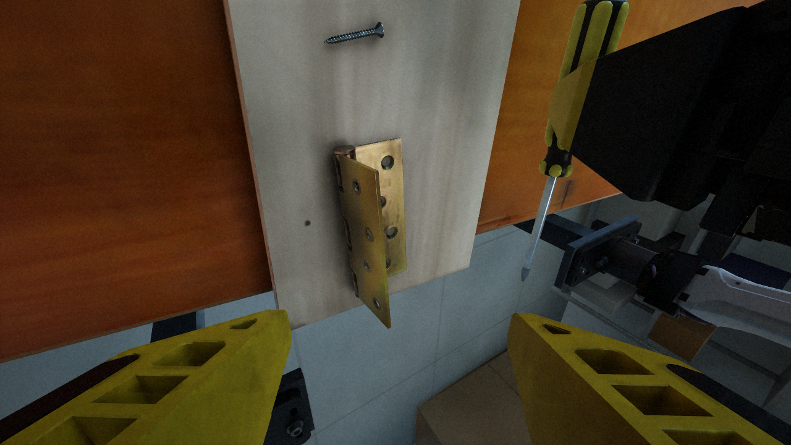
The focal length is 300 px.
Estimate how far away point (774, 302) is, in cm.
29.8
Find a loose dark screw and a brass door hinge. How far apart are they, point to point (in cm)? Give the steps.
Loose dark screw: at (380, 32), depth ~ 14.6 cm
Brass door hinge: at (369, 265), depth ~ 17.2 cm
Difference across the image ~ 11.8 cm
Depth difference = 17.2 - 14.6 = 2.6 cm
Straight-line distance = sqrt(difference across the image**2 + depth difference**2) = sqrt(11.8**2 + 2.6**2) = 12.1 cm
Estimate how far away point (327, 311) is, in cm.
21.0
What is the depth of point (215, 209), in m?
0.178
